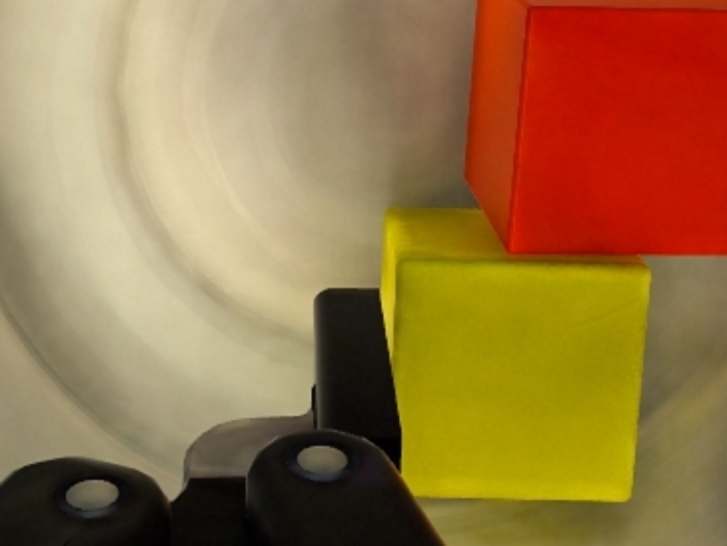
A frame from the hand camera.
[INFO] the surface at (590, 421) distance from the surface at (32, 483): 84 mm
[INFO] the surface at (590, 421) depth: 186 mm
[INFO] spatial distance the surface at (574, 323) to the surface at (656, 249): 13 mm
[INFO] spatial distance the surface at (718, 305) to the surface at (216, 13): 79 mm
[INFO] the surface at (656, 249) observed depth: 184 mm
